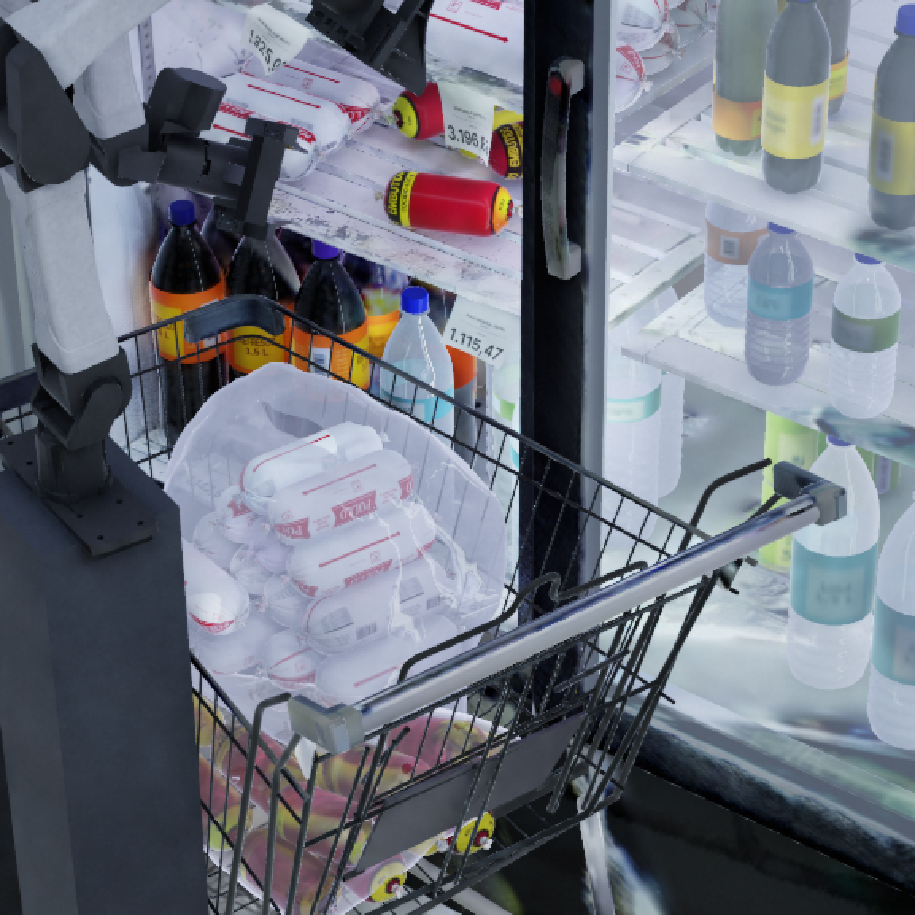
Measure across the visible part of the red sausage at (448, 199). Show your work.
Real size ≈ 6.1 cm
Opposite edges: (444, 231), (451, 176)
Size in the image = √((451 - 444)² + (231 - 176)²) = 55 px
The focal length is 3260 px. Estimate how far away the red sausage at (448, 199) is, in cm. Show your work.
Distance from the camera = focal length × real size / size in the image = 3260 × 6.1 / 55 = 361.6 cm
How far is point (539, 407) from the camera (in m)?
3.33
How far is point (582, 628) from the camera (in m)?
2.88
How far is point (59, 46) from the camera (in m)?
2.69
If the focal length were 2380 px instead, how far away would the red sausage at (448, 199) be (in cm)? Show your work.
Distance from the camera = focal length × real size / size in the image = 2380 × 6.1 / 55 = 264.0 cm
